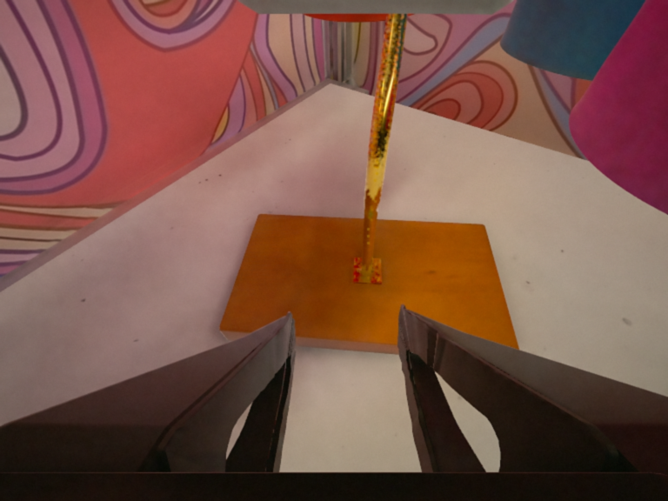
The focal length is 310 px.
The up/down move of the end effector in its own frame that lines it up with the surface at x=376, y=193 is 41 millimetres up.
The TCP must translate sideways to align with the surface at x=376, y=193, by 15 millimetres right.
The along-axis distance from the fingertips to the surface at x=410, y=259 works out to 148 millimetres.
Relative to the gripper, the surface at x=410, y=259 is on the right.
With the gripper as reference, the surface at x=175, y=229 sits to the left.
